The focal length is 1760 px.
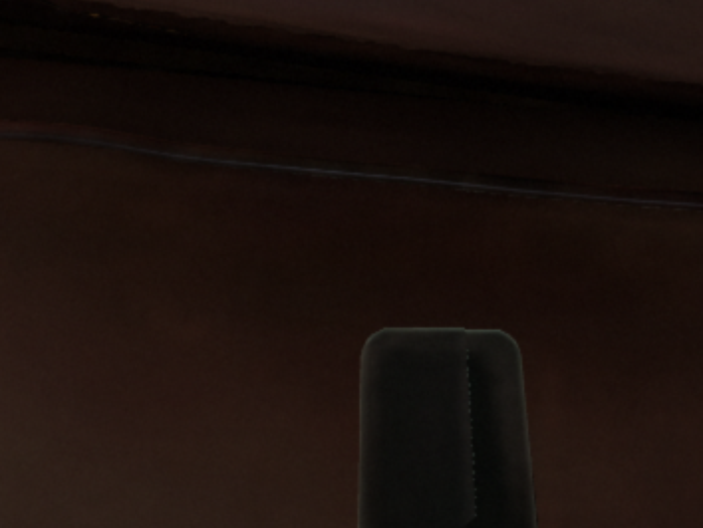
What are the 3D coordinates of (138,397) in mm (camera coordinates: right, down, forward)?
(-44, 27, 362)

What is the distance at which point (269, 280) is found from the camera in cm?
36.6

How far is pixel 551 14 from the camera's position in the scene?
27.1 centimetres

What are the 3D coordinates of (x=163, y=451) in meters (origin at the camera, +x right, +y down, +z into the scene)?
(-0.038, 0.038, 0.360)

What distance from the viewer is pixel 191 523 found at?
35.8 centimetres

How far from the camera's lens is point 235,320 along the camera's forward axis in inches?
14.35

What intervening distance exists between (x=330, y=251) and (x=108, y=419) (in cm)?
5.7

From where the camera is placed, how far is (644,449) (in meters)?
0.36

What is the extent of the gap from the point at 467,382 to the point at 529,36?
0.20 metres

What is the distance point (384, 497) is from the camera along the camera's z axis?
0.345 ft

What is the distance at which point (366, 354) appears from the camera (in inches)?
4.58

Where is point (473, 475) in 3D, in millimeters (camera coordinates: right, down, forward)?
(7, 13, 106)

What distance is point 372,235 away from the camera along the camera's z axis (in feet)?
1.21

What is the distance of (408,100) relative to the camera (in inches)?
16.78
